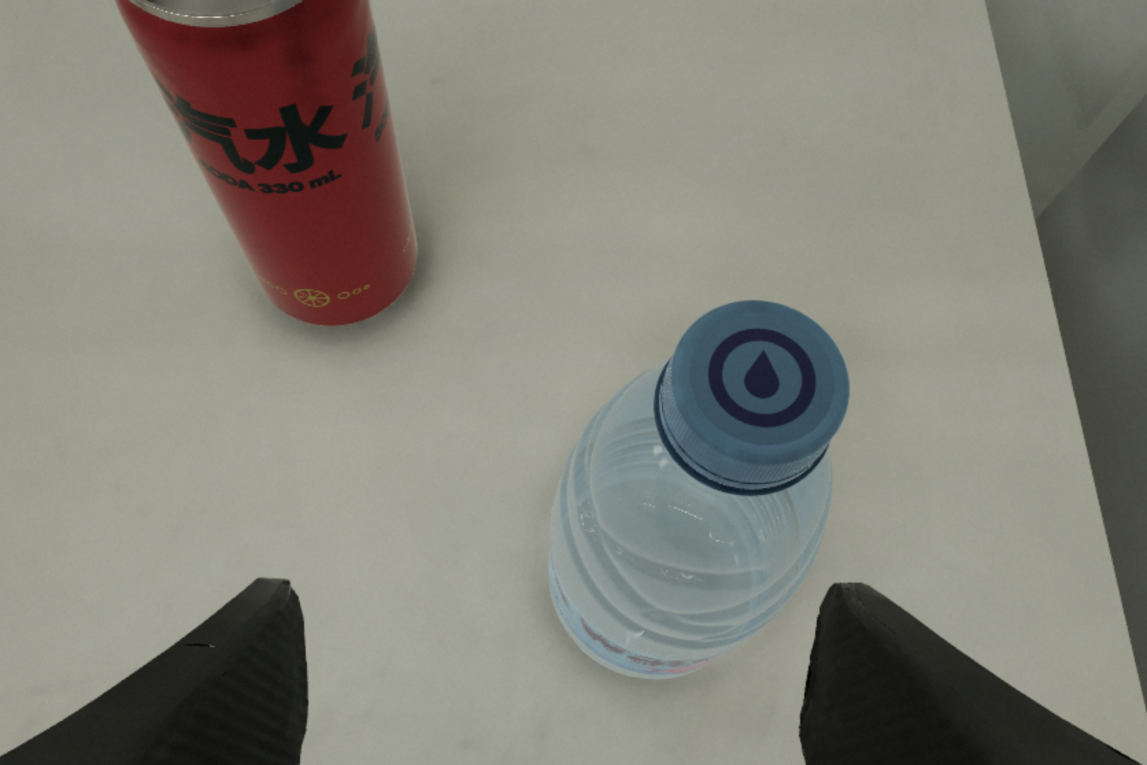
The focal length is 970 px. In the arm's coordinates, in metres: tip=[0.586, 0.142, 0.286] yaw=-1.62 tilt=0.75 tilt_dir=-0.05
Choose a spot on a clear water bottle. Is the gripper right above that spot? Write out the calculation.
Clear water bottle: at (639, 572)
Spot straight below the gripper: (536, 747)
Gap right in the image ~ 0.019 m
Gap up in the image ~ 0.031 m
Image right, in the arm's axes = (cos(yaw), sin(yaw)) = (cos(-1.62), sin(-1.62)) = (-0.049, -0.999)
Image up, in the arm's axes = (-sin(yaw), cos(yaw)) = (0.999, -0.049)
Move = gap right * image right + gap up * image up = 0.019 * (-0.049, -0.999) + 0.031 * (0.999, -0.049) = (0.030, -0.020) m
New position = tip + move = (0.586, 0.142) + (0.030, -0.020) = (0.616, 0.122) m
Length of the move = sqrt(0.030**2 + (-0.020)**2) = 0.036 m
Lined up (within 0.02 m)? 0.036 >= 0.02, so no
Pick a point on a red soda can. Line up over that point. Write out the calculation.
Red soda can: at (236, 81)
Spot straight below the gripper: (536, 747)
Gap right in the image ~ -0.075 m
Gap up in the image ~ 0.136 m
Image right, in the arm's axes = (cos(yaw), sin(yaw)) = (cos(-1.62), sin(-1.62)) = (-0.049, -0.999)
Image up, in the arm's axes = (-sin(yaw), cos(yaw)) = (0.999, -0.049)
Move = gap right * image right + gap up * image up = -0.075 * (-0.049, -0.999) + 0.136 * (0.999, -0.049) = (0.140, 0.068) m
New position = tip + move = (0.586, 0.142) + (0.140, 0.068) = (0.726, 0.210) m
Length of the move = sqrt(0.140**2 + 0.068**2) = 0.156 m
Lined up to begin with (within 0.02 m)? 0.156 >= 0.02, so no
